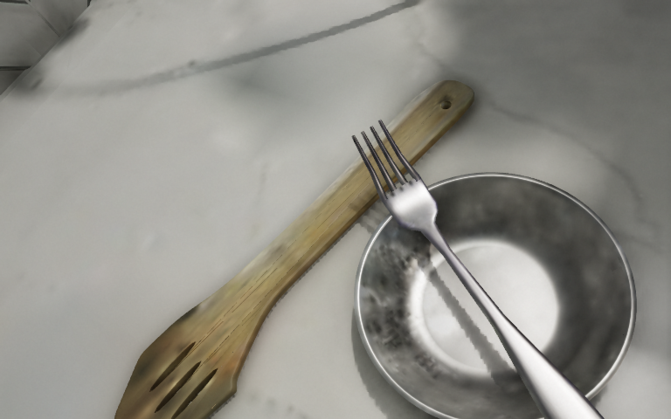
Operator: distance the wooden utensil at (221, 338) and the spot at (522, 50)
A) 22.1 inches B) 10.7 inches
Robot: B) 10.7 inches
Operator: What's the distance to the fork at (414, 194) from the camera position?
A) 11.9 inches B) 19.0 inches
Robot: A) 11.9 inches
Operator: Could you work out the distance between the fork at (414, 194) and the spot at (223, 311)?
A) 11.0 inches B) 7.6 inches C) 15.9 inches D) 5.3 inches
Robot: D) 5.3 inches
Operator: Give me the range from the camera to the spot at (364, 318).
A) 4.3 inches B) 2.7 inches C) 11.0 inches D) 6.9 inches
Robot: C) 11.0 inches
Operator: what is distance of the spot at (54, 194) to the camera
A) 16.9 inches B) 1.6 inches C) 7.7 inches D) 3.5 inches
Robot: A) 16.9 inches
